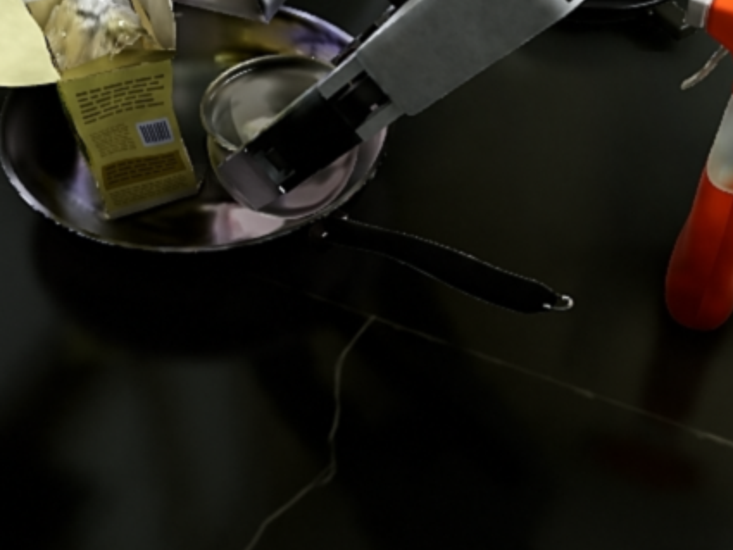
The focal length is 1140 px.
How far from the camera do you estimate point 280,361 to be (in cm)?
67.0

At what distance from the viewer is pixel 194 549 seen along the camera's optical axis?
0.592 m

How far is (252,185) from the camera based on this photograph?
64.5 cm

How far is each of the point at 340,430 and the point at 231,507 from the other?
72 mm

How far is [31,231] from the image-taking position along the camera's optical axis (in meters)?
0.737

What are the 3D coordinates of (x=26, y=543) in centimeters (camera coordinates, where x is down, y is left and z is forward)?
(13.3, 16.8, 59.5)

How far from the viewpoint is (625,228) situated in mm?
742

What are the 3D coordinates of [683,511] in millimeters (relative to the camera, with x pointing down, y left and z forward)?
(125, -169, 605)

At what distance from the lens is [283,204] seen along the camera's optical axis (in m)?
0.704

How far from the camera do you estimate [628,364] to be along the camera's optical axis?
0.668 m

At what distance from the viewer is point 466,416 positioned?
64.4cm

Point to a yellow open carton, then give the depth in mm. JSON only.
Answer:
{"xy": [126, 140], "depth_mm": 697}
